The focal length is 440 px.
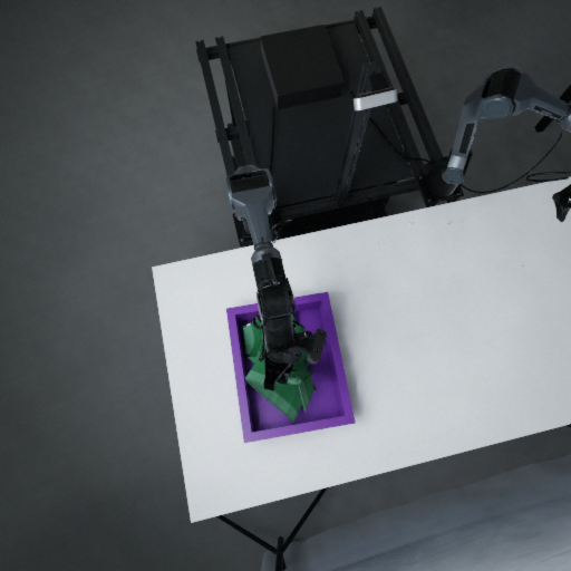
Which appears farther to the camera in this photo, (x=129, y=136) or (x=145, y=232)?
(x=129, y=136)

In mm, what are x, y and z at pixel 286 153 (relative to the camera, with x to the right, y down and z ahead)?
(2, -440, 1450)

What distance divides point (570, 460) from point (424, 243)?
116.1cm

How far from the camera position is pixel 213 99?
1491 millimetres

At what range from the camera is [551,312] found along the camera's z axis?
1257mm

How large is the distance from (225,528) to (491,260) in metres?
1.430

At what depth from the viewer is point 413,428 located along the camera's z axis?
115.9cm

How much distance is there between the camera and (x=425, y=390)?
46.81 inches

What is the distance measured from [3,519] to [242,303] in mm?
1441

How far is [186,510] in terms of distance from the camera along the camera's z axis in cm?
177.4

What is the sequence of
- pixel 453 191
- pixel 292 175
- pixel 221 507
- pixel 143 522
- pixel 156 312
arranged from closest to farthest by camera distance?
pixel 221 507 < pixel 453 191 < pixel 292 175 < pixel 143 522 < pixel 156 312

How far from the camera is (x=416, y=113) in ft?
4.827

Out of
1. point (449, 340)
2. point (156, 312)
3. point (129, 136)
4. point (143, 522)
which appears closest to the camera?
point (449, 340)

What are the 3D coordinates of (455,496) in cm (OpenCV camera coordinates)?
(63.8, 79.2, 163.2)

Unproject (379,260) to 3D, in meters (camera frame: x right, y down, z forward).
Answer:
(0.282, -0.075, 1.304)

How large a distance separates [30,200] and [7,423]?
1078 mm

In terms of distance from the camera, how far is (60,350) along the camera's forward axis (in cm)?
196.9

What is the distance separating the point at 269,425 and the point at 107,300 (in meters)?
1.225

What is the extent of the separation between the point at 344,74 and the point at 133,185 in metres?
1.220

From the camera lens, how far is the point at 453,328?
4.074ft

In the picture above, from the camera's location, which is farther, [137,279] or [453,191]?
[137,279]

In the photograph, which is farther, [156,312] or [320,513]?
[156,312]

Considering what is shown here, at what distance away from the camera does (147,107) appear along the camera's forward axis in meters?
2.371
